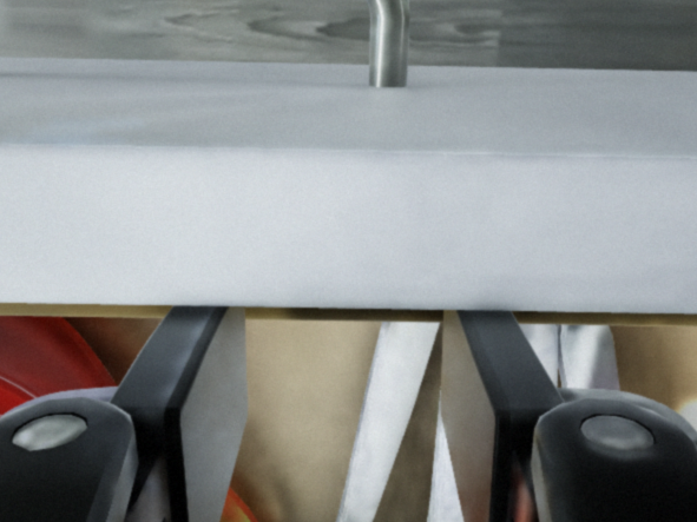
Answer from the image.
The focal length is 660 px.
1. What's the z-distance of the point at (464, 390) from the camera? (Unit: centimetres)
7.5cm.
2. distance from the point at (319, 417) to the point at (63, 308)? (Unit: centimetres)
11.0cm.
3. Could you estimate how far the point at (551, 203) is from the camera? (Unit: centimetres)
7.4cm.
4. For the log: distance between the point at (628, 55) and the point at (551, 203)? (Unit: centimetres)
87.5cm.
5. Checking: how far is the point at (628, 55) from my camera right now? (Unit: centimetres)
84.3cm.
